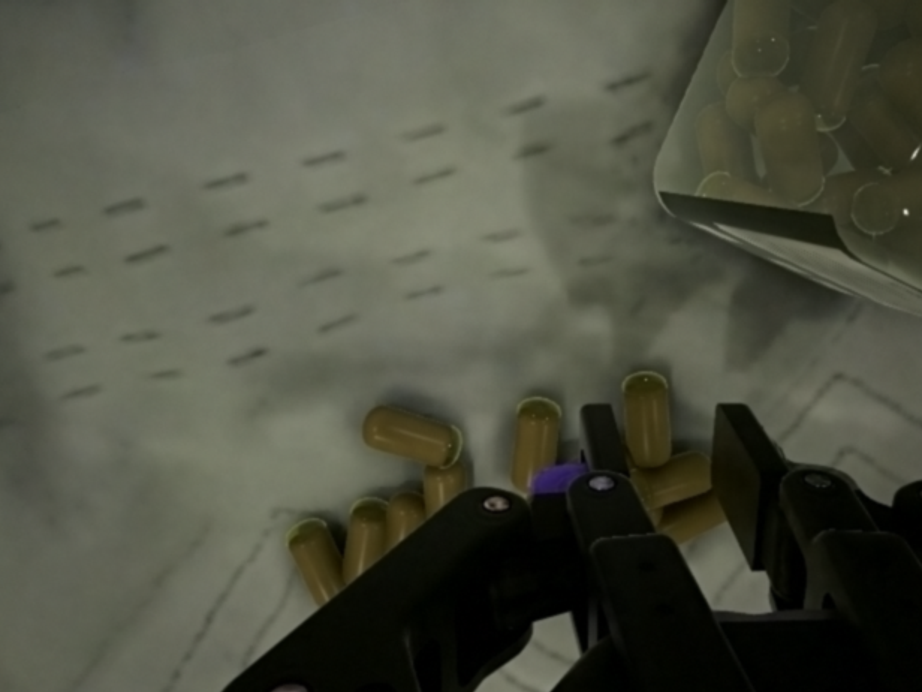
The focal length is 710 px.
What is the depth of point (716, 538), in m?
0.216
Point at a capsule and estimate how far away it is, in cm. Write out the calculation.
Position in the image: (641, 394)
Opposite edges: (643, 371), (650, 467)
Size in the image = sqrt((650 - 643)^2 + (467 - 371)^2) = 96 px
Physical size: about 2.7 cm
Distance = focal length * physical size / size in the image = 710 * 2.7 / 96 = 20.0 cm
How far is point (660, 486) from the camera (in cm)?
19.4
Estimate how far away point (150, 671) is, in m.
0.213
